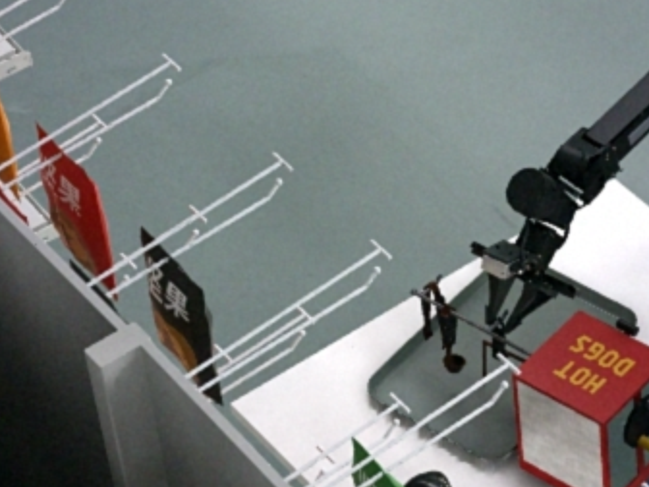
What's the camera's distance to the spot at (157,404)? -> 10.9 ft
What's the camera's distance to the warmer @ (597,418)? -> 14.1 ft
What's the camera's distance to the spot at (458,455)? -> 14.9 ft
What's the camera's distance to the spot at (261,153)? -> 20.1 ft
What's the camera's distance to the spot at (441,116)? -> 20.2 ft
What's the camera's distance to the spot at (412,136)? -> 20.1 ft
